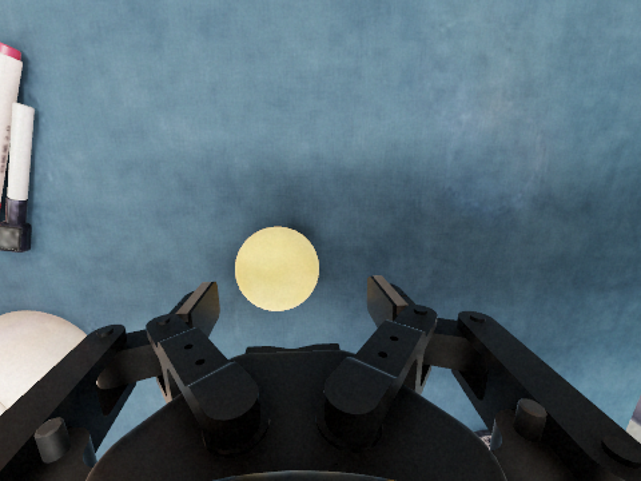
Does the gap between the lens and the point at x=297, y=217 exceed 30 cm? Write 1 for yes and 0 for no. 0
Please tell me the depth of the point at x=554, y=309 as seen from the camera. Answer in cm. 27.5 cm
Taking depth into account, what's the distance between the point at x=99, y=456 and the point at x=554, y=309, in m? 0.495 m
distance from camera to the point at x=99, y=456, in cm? 25.2 cm
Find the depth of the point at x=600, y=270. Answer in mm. 270 mm
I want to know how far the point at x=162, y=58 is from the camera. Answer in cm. 17.4 cm
